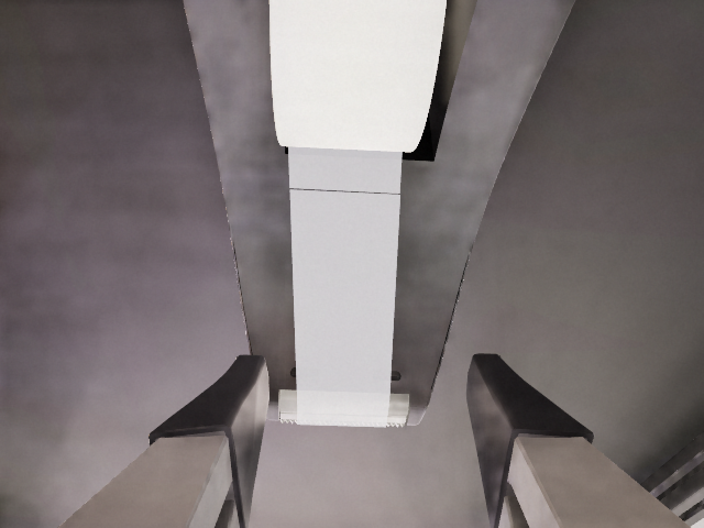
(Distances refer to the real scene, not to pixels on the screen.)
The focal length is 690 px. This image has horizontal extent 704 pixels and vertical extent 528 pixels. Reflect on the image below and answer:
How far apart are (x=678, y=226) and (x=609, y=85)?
2.25 inches

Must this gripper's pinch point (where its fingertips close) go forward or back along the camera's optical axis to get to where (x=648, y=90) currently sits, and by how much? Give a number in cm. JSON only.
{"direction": "forward", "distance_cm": 2.8}

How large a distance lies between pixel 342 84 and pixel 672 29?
101 millimetres

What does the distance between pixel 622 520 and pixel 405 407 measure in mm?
60

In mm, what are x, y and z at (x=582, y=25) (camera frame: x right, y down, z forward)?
(49, -51, 146)

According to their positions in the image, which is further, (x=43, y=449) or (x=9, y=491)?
(x=9, y=491)

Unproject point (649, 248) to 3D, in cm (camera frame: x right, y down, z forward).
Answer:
(8.7, -0.5, 20.1)

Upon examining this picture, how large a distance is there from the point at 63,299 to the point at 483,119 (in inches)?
6.33

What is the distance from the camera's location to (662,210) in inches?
7.43

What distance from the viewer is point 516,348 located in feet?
0.792

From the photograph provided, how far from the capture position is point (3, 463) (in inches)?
12.47

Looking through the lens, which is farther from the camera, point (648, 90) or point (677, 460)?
point (677, 460)

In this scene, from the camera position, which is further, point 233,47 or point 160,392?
point 160,392

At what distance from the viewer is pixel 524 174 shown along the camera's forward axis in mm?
179

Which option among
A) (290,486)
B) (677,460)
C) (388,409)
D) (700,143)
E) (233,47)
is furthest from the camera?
(290,486)

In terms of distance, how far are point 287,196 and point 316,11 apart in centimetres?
5.9

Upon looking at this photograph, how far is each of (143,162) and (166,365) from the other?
3.91 inches

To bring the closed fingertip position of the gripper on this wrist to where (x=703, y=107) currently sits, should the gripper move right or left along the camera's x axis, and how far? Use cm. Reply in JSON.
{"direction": "right", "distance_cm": 8.0}

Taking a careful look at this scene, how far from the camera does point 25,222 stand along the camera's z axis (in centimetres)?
19.3

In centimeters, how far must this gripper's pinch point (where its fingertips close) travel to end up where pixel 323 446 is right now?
18.1

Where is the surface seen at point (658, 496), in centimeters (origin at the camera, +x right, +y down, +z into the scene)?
(14.5, 11.0, 32.5)

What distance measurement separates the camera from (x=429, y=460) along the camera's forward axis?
1.024ft

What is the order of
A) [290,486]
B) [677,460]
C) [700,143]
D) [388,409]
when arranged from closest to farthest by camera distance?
[388,409], [700,143], [677,460], [290,486]

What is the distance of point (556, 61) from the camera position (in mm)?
153

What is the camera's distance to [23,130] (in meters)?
0.168

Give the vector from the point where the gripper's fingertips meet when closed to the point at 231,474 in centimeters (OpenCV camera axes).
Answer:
(-2.2, 1.1, -2.3)

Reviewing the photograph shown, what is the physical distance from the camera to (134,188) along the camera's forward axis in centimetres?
18.3
